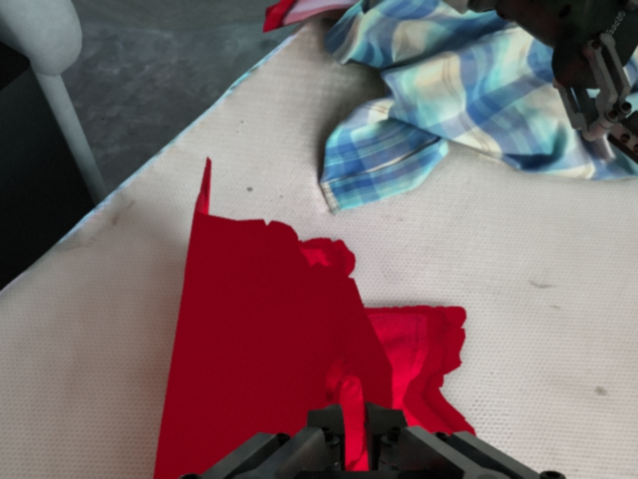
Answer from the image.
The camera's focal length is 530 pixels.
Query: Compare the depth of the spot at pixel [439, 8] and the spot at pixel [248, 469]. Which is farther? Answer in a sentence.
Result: In this photo, of the spot at pixel [439, 8] and the spot at pixel [248, 469], the more distant one is the spot at pixel [439, 8].
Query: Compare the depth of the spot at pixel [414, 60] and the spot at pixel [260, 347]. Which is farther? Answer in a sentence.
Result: In this photo, of the spot at pixel [414, 60] and the spot at pixel [260, 347], the more distant one is the spot at pixel [414, 60].
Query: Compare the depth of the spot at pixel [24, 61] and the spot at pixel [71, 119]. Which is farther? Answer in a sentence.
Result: In this photo, of the spot at pixel [24, 61] and the spot at pixel [71, 119], the more distant one is the spot at pixel [71, 119].
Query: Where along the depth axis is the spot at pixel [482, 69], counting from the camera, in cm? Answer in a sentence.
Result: The estimated depth of the spot at pixel [482, 69] from the camera is 48 centimetres.
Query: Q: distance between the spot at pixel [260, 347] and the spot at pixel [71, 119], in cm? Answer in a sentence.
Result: From the spot at pixel [260, 347] to the spot at pixel [71, 119] it is 37 centimetres.
